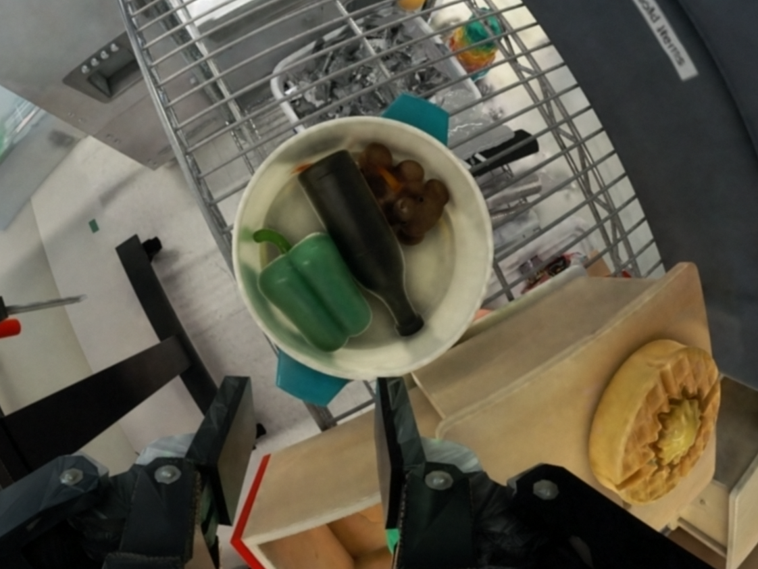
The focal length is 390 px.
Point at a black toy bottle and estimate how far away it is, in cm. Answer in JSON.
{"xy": [335, 201], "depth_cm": 19.5}
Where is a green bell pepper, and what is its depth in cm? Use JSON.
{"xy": [296, 274], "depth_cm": 18.7}
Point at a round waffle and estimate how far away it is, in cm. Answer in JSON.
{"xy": [648, 455], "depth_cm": 10.0}
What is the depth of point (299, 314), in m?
0.192
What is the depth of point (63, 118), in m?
0.506
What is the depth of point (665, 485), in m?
0.100
